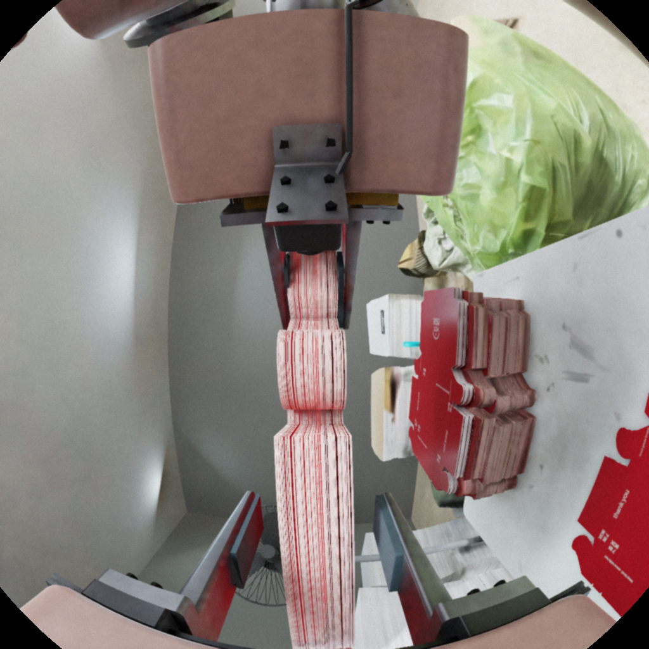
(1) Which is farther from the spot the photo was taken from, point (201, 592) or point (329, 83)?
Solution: point (329, 83)
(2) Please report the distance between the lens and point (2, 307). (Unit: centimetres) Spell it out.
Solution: eighty-seven centimetres
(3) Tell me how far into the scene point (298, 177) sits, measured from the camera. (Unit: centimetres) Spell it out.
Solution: ten centimetres
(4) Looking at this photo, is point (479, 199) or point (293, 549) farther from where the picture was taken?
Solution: point (479, 199)
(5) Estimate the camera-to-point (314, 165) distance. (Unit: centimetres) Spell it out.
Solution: ten centimetres
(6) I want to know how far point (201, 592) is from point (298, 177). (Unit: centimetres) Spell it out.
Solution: fourteen centimetres
